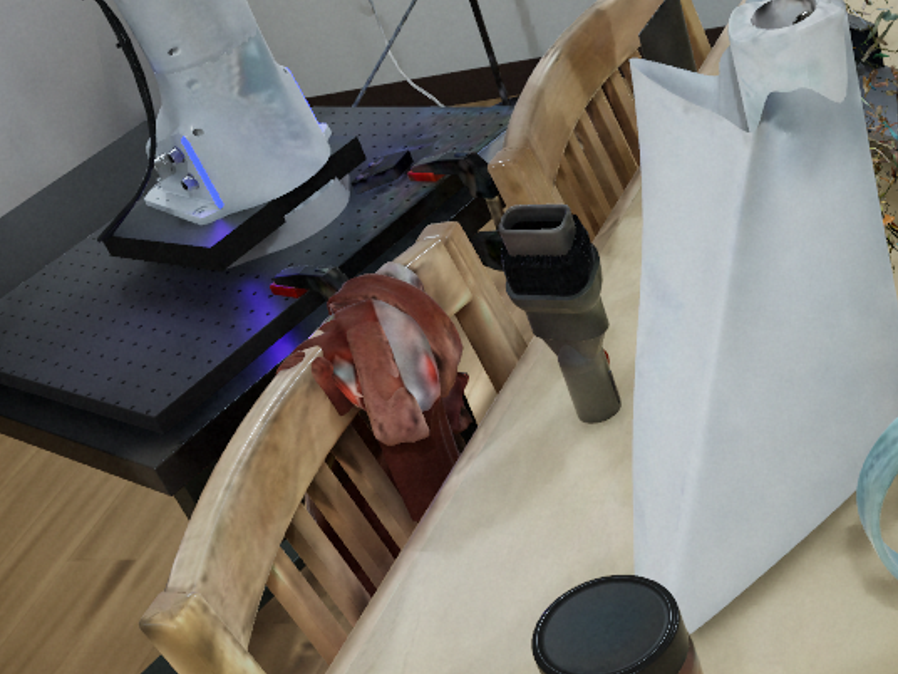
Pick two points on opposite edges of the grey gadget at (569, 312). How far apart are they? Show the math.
Real size ≈ 5.7 cm
Opposite edges: (528, 318), (604, 307)
Size in the image = √((604 − 528)² + (318 − 307)²) = 77 px
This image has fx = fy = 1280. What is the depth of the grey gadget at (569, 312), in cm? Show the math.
Depth = focal length × real size ÷ size in the image = 1280 × 5.7 ÷ 77 = 94.8 cm
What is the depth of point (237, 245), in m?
1.235
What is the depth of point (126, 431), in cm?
114.1
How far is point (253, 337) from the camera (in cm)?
115.6
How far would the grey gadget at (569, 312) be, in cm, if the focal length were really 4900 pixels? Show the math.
Depth = focal length × real size ÷ size in the image = 4900 × 5.7 ÷ 77 = 362.7 cm
